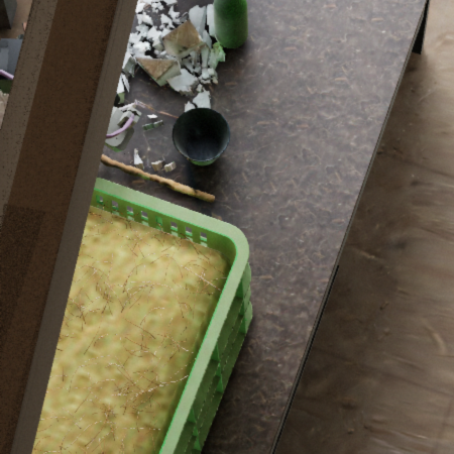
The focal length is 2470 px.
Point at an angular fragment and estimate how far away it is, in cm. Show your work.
Position in the image: (183, 45)
Edge pixels: (166, 51), (197, 31)
Size in the image = √((197 - 166)² + (51 - 31)²) = 37 px
Actual size ≈ 6.3 cm
Distance = focal length × actual size / size in the image = 2470 × 6.3 / 37 = 420.6 cm
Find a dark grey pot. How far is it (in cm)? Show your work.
Position in the image: (193, 132)
Edge pixels: (181, 115), (220, 154)
Size in the image = √((220 - 181)² + (154 - 115)²) = 55 px
Actual size ≈ 9.5 cm
Distance = focal length × actual size / size in the image = 2470 × 9.5 / 55 = 426.6 cm
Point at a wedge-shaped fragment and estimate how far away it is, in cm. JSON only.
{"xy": [149, 66], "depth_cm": 414.1}
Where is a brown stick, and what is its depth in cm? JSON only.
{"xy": [172, 184], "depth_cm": 409.0}
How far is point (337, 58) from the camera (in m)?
4.194
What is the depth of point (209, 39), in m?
4.185
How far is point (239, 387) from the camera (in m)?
4.003
